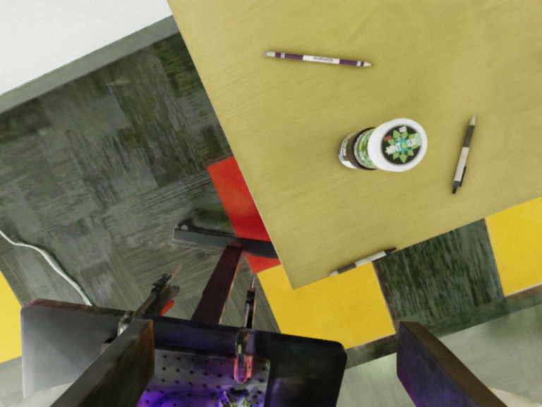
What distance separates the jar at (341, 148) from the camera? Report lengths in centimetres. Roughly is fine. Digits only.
41
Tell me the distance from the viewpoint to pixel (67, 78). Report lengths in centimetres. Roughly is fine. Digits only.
108
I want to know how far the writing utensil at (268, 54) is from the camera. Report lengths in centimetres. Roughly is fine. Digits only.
40
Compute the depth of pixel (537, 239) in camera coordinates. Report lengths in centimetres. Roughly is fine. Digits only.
122
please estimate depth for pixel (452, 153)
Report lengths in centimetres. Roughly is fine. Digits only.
43
